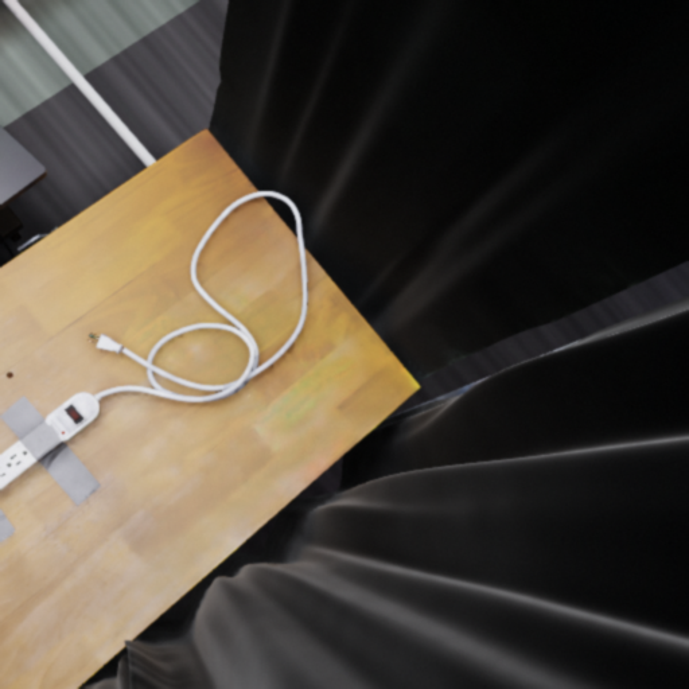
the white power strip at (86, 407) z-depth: 4 ft
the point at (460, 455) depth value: 4 ft
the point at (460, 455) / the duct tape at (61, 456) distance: 2 ft
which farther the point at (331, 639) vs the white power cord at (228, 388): the white power cord at (228, 388)
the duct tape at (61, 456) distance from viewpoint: 4 ft
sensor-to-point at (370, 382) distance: 5 ft
